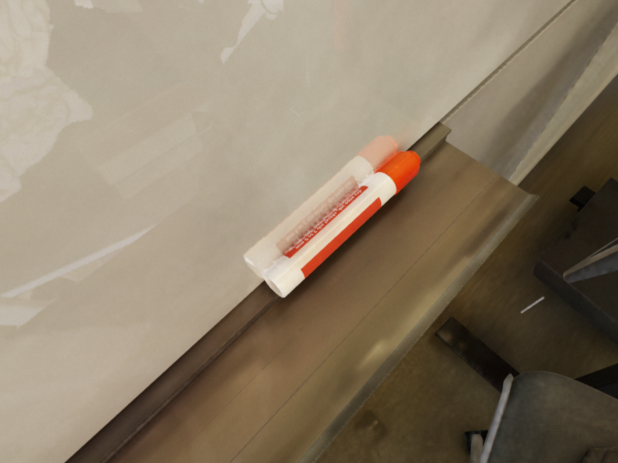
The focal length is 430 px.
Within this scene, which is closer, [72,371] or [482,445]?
[72,371]

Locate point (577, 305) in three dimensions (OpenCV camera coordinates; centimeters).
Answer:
(67.4, 18.6, 108.6)

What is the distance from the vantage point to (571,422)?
342 millimetres

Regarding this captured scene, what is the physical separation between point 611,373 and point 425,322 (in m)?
0.75

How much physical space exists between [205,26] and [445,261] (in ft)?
0.65

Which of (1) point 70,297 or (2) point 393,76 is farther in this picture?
(2) point 393,76

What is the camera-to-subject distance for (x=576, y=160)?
4.666 feet

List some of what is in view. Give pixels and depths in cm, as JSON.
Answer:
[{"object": "red marker", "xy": [293, 261], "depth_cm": 22.3}]

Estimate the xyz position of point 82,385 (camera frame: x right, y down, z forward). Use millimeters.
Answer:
(-85, 58, 161)

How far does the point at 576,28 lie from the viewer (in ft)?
1.47

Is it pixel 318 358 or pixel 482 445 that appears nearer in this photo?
pixel 318 358

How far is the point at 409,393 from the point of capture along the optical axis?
1.06 metres

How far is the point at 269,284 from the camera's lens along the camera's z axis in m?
0.23

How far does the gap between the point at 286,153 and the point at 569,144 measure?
158.4 cm

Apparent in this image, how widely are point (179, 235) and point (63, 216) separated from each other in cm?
4.6

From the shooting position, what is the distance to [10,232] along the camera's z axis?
96mm

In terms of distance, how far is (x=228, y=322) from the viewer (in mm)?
225

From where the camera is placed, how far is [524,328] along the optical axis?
3.753 feet
